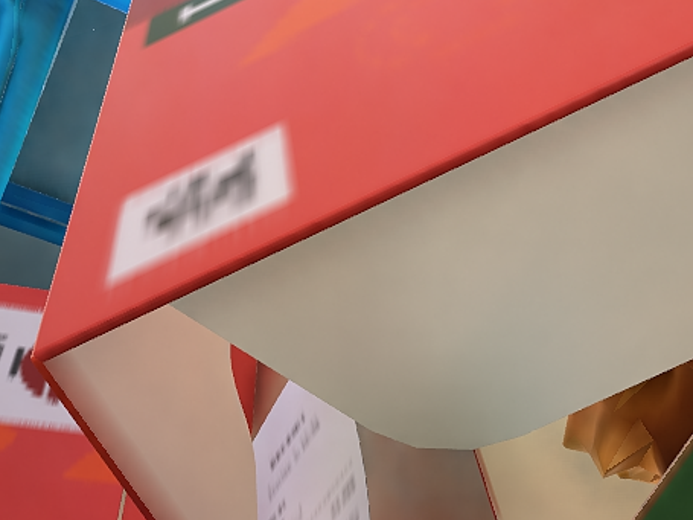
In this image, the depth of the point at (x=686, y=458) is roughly 12.1 cm.
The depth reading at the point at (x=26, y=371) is 46.1 cm.
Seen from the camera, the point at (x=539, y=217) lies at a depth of 10.7 cm.
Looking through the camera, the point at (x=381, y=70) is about 12.4 cm away.
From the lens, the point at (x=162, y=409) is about 13.1 cm away.
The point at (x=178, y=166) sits 12.8 cm from the camera.
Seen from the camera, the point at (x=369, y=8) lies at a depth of 14.5 cm.
